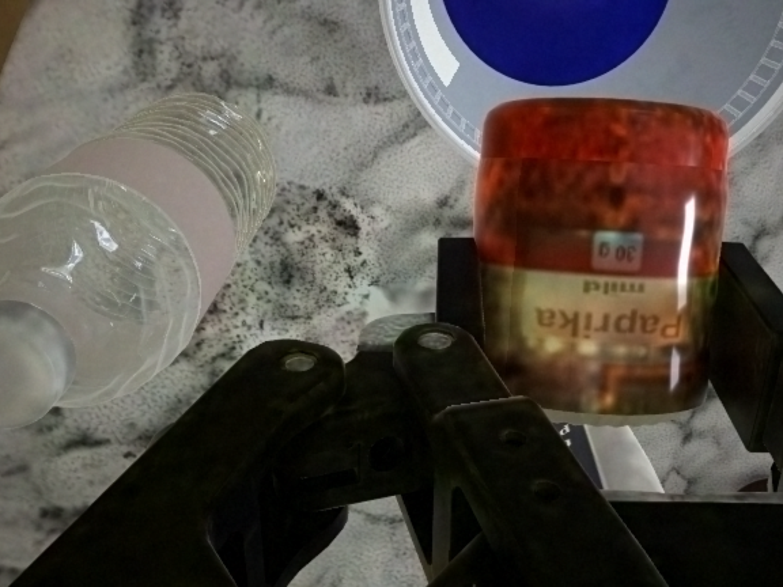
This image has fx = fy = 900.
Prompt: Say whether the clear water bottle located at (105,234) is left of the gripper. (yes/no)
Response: Yes

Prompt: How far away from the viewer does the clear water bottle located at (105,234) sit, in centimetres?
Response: 22.8 centimeters

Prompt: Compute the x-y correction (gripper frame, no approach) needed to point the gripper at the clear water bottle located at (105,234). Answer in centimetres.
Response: Left 11.1 centimeters, down 1.3 centimeters

